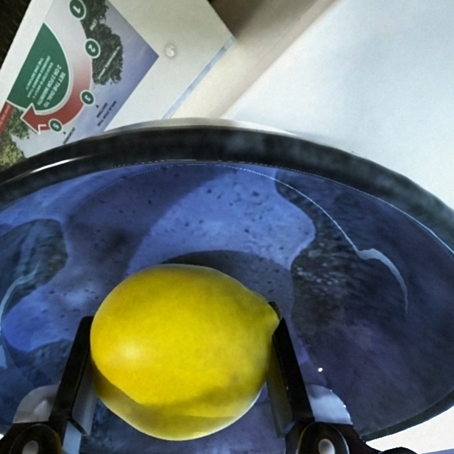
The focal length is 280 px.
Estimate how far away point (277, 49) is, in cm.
9.2
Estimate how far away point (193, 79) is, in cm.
23.4
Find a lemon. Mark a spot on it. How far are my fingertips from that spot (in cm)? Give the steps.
Where the fingertips would meet: at (183, 314), depth ≈ 12.1 cm
Lemon: at (199, 344), depth ≈ 8.5 cm
Forward = object depth - fingertip depth = 8.5 - 12.1 = -3.6 cm
Right of the fingertips ≈ 0.6 cm
Down from the fingertips ≈ 0.1 cm
Total distance = √(forward² + right² + down²) = √((-3.6)² + 0.6² + 0.1²) = 3.7 cm
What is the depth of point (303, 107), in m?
0.096
